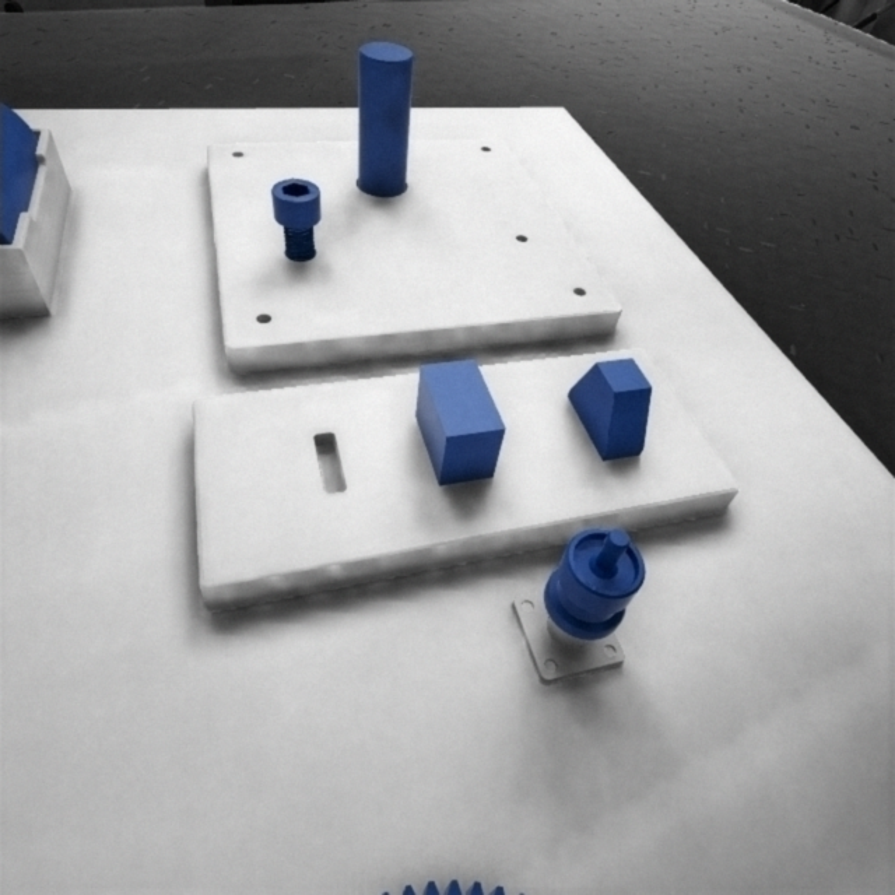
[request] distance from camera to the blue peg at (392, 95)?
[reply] 19.0 cm
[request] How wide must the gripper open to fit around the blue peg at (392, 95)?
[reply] 1.6 cm
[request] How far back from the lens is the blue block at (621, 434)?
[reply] 14.3 cm
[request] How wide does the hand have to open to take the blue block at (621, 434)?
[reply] 1.8 cm
